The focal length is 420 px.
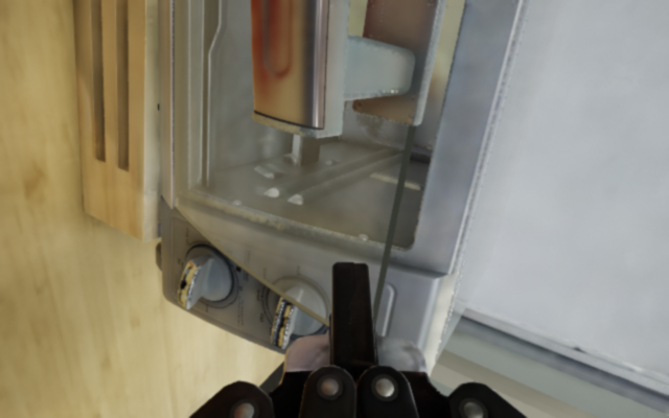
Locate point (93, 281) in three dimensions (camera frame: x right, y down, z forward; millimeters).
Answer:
(-183, 55, 320)

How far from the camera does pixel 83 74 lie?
0.854 feet

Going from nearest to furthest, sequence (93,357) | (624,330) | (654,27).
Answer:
(93,357)
(654,27)
(624,330)

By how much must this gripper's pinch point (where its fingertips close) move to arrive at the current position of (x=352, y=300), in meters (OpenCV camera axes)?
(0.000, 0.002, -0.020)

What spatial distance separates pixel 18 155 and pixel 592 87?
612mm

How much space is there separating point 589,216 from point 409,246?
49.8cm

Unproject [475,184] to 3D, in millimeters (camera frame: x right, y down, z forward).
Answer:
(66, -12, 198)

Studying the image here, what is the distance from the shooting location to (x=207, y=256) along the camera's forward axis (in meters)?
0.245

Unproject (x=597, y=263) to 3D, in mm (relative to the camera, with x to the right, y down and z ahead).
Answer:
(385, 80, 618)

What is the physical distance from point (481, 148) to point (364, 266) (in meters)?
0.097

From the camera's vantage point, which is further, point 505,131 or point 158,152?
point 158,152

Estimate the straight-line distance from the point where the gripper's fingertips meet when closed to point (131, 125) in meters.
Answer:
0.183

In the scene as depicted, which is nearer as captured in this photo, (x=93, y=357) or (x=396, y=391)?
(x=396, y=391)

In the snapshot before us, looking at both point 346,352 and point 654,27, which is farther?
point 654,27

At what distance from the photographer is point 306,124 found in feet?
0.283

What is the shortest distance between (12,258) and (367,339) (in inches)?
10.38

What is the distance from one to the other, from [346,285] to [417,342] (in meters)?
0.123

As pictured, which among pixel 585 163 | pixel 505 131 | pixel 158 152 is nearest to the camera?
pixel 505 131

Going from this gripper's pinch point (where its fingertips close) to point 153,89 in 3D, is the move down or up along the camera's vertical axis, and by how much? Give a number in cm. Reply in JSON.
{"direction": "up", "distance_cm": 9.2}

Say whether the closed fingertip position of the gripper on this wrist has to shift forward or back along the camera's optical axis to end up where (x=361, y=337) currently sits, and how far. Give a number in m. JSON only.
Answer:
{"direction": "back", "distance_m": 0.031}

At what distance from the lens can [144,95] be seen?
237 mm

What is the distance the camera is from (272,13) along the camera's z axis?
0.082 metres

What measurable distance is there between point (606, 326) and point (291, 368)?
0.702 m

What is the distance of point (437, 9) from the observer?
0.356 ft

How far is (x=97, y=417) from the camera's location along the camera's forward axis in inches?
14.37

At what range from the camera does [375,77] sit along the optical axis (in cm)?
10.1

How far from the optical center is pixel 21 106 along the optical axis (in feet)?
0.799
